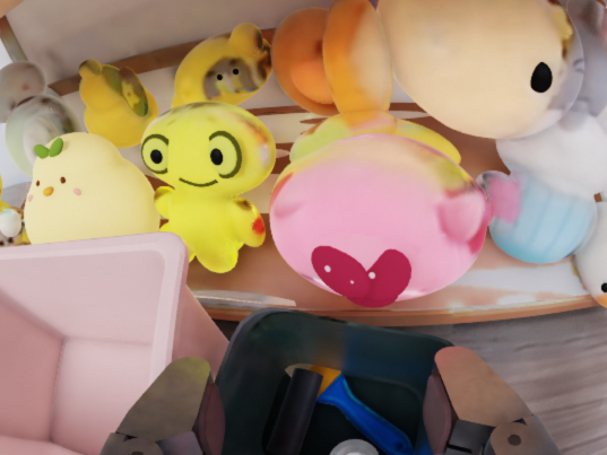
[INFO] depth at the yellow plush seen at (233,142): 26.3 cm
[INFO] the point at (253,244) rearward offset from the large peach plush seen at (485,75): 9.6 cm
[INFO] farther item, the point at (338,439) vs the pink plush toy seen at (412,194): the point at (338,439)
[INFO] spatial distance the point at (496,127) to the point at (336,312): 22.1 cm
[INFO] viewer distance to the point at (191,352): 22.1 cm
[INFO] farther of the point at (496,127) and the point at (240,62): the point at (240,62)
